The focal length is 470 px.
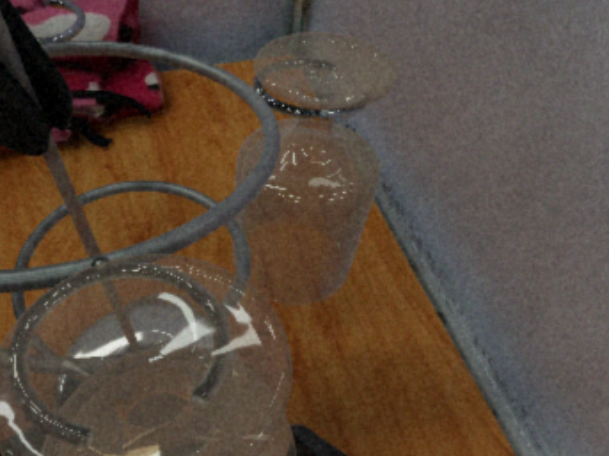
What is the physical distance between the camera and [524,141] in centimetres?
37.0

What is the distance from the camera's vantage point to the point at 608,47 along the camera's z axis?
1.019 feet

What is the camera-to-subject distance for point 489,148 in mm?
404

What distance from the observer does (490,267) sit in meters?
0.41

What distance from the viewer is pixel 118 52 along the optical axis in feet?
0.70

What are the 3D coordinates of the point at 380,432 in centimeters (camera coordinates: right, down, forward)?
(5.3, 15.7, 34.4)

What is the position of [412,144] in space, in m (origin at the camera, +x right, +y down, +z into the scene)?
(0.094, -0.070, 0.504)

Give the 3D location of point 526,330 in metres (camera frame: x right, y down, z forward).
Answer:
(0.160, 0.086, 0.382)

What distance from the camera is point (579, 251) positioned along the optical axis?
334mm

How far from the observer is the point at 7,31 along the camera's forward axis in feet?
0.42

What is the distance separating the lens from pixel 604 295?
12.57 inches

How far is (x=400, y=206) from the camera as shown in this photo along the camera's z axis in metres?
0.54
